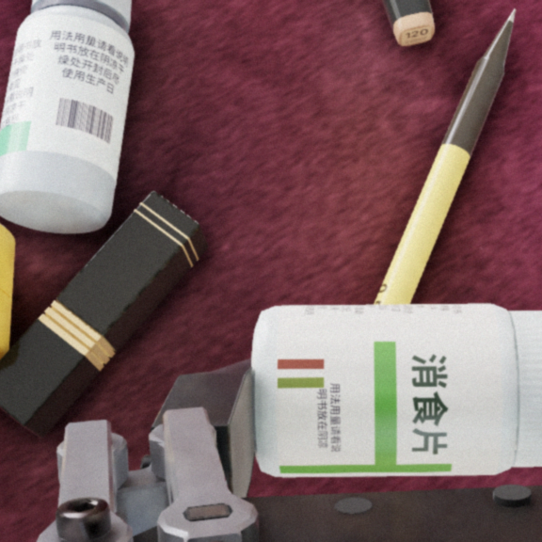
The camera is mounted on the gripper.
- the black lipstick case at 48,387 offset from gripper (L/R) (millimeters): left: 91
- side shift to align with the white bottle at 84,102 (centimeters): left: 8.5
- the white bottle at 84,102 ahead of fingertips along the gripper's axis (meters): 0.080
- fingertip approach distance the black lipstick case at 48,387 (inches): 2.0
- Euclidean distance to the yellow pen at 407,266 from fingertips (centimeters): 7.5
